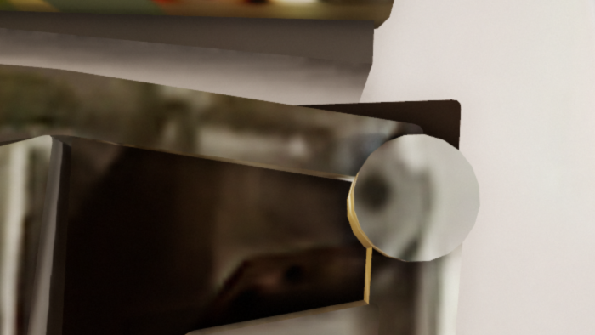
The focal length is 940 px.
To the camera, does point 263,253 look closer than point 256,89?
Yes

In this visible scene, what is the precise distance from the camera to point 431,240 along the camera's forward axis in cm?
8.4

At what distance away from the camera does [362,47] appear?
11.2 centimetres

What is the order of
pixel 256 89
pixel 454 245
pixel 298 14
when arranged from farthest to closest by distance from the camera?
pixel 256 89
pixel 298 14
pixel 454 245

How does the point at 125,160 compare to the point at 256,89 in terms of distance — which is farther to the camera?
the point at 256,89

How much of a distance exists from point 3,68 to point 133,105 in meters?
0.015

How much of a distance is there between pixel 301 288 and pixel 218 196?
13 millimetres

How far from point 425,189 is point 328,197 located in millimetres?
17

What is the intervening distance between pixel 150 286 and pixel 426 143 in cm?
3.5

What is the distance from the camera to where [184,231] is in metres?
0.100

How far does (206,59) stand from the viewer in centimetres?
11.9

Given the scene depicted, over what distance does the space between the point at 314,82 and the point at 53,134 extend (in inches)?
1.59

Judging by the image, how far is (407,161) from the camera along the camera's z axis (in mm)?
85

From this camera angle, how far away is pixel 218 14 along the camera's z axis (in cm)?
11.3

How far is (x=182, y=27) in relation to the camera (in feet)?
0.370

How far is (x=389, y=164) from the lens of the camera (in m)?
0.085

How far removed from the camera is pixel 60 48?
12.1 cm

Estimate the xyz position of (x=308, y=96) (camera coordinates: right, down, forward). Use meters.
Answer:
(0.002, -0.010, 0.139)

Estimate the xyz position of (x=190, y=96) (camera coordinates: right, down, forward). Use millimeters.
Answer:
(-11, -7, 96)

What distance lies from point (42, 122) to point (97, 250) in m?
0.015

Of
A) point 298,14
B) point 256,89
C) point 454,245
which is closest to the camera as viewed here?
point 454,245

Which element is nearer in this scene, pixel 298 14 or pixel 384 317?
pixel 384 317

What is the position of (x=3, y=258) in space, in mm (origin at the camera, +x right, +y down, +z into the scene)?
(-31, 9, 98)
